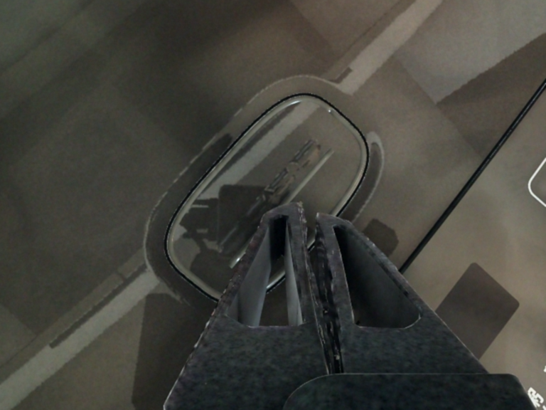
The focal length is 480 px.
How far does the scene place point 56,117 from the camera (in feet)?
0.403

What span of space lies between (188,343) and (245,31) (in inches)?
3.22

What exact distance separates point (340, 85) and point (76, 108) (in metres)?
0.069

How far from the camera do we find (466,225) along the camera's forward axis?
0.123 m

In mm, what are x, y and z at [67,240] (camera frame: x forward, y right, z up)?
(118, -51, -9)

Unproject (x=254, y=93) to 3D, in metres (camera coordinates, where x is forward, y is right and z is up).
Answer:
(0.126, -0.005, 0.029)

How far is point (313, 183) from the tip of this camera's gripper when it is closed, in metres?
0.018

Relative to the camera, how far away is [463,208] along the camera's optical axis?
12.3 cm

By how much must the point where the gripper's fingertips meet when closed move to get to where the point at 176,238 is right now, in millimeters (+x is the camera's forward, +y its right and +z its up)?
(10, -30, -3)

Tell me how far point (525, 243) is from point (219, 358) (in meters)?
0.101

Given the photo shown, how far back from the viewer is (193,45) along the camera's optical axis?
0.127 meters

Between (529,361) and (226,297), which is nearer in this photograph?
(226,297)

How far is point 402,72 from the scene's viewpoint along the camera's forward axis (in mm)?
129

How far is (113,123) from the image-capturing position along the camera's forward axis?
123 mm

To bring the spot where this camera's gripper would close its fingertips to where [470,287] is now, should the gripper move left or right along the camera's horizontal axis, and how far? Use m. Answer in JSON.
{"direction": "right", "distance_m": 0.044}

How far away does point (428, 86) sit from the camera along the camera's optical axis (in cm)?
12.9

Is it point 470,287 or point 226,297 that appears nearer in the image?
point 226,297

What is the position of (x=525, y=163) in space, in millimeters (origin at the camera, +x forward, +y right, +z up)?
(127, 67, 11)

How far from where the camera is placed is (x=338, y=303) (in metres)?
0.065

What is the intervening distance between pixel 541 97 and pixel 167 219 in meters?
0.105

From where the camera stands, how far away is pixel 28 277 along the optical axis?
0.117 metres

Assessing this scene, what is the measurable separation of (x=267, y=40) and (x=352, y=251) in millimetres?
66

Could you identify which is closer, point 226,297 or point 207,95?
point 226,297

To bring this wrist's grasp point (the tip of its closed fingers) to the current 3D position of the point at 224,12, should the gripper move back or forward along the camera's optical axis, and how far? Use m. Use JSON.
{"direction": "forward", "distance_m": 0.019}
